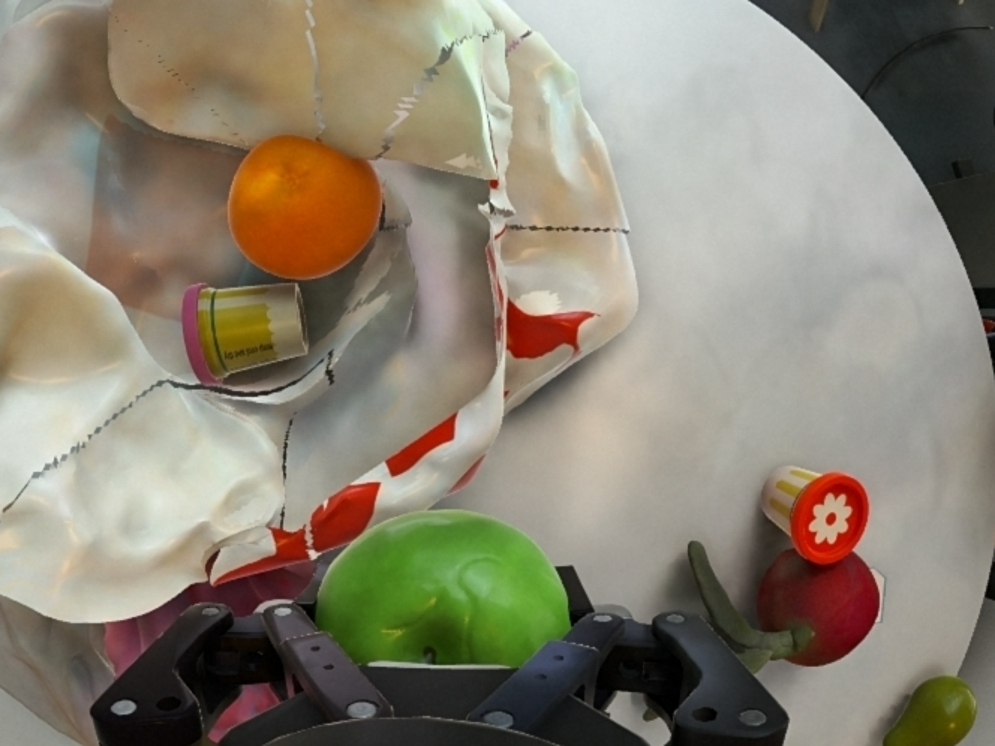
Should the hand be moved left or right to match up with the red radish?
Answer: To grasp the red radish, the jaws have to slide right.
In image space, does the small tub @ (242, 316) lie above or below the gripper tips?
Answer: The small tub @ (242, 316) appears above the gripper tips in the shot.
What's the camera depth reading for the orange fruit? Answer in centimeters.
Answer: The distance between the lens and the orange fruit is 23.5 cm.
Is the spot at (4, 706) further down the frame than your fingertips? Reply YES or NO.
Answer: YES.
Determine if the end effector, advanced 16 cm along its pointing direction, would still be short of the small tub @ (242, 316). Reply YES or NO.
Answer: NO
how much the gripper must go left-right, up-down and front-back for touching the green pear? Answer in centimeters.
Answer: To bring the fingertips to the green pear, the gripper must move 37.8 cm to the right, 19.7 cm down and 8.0 cm forward.
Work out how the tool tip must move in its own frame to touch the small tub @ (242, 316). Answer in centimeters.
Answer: In the end effector's own frame, reaching the small tub @ (242, 316) takes a move of 9.8 cm to the left, 9.8 cm up and 7.0 cm forward.
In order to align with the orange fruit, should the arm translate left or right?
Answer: To bring the tool in line with the orange fruit, nudge it left.
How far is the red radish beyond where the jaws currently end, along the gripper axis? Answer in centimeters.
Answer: The approach-axis offset between the TCP and the red radish is 8.3 cm.
